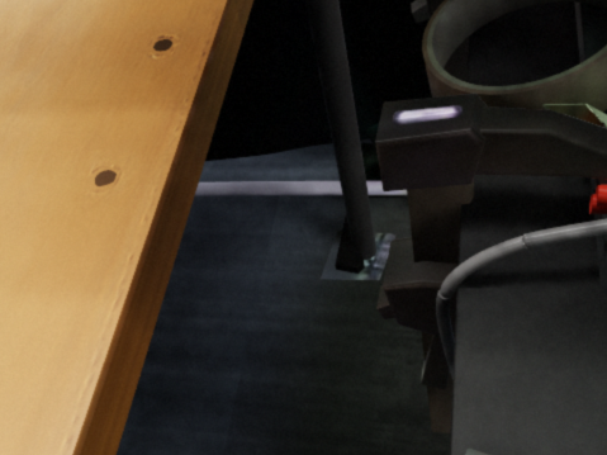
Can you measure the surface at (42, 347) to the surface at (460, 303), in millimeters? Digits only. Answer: 137
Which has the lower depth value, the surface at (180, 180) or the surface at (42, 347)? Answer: surface at (42, 347)
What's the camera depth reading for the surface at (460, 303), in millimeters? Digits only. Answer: 247
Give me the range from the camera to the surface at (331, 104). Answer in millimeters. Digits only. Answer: 1008
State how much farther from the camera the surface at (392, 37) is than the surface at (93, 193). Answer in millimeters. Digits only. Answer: 956
